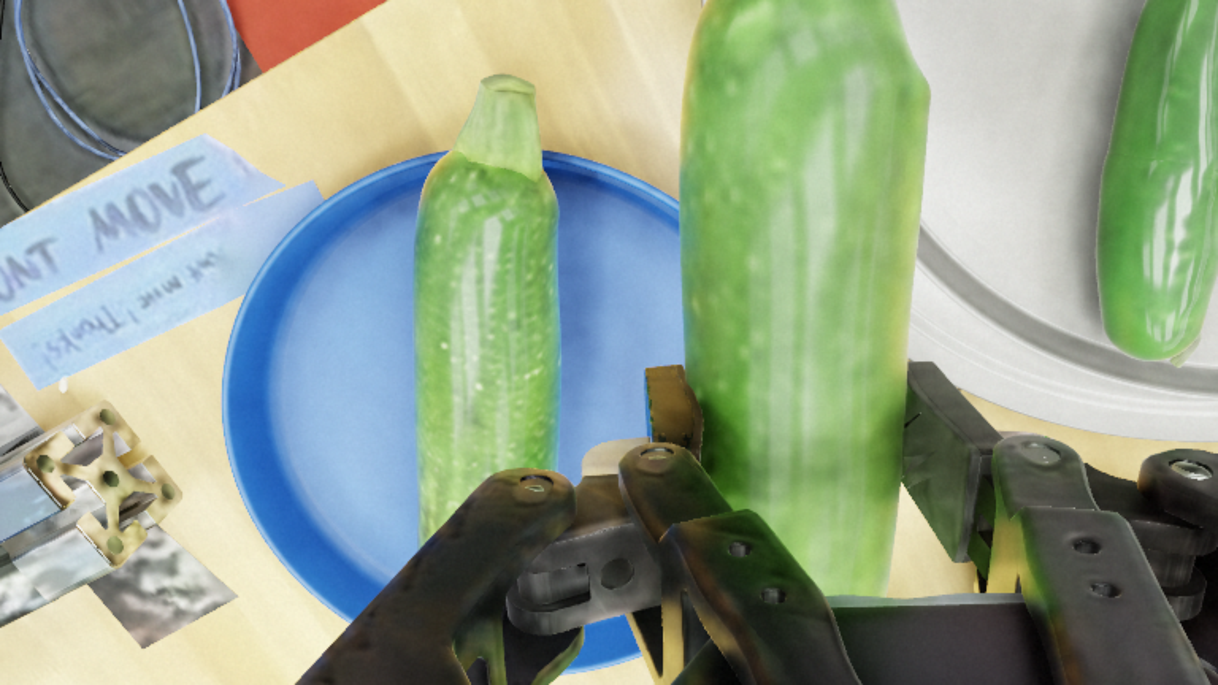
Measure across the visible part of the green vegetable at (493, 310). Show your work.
Real size ≈ 4.0 cm
Edge pixels: (412, 312), (559, 310)
Size in pixels = √((559 - 412)² + (312 - 310)²) = 147 px
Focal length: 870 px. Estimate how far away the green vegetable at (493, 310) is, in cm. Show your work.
Depth = focal length · real size / size in pixels = 870 · 4.0 / 147 = 23.7 cm
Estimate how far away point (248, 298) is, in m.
0.262
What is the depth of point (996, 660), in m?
0.091
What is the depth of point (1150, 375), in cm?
27.6
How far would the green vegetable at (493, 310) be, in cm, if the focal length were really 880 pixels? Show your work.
Depth = focal length · real size / size in pixels = 880 · 4.0 / 147 = 23.9 cm
